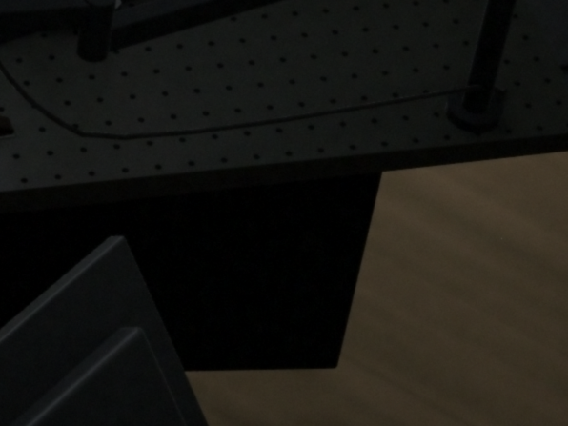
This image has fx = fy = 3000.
please estimate depth for the spot at pixel (12, 233)
Use feet.
Answer: 10 feet.
Distance of the spot at pixel (9, 175) from the lens, in feet?
Answer: 8 feet.
Work out how far the spot at pixel (523, 284) is from the spot at pixel (276, 283). Use feet.
Answer: 2 feet.
What's the camera depth reading for the spot at pixel (567, 216), in feet?
Answer: 13 feet.
State how much farther from the camera the spot at pixel (523, 284) is than the spot at pixel (276, 283). Use feet.
Answer: 2 feet.
quick check: the spot at pixel (457, 186) or the spot at pixel (192, 187) closer to cam?
Answer: The spot at pixel (192, 187).
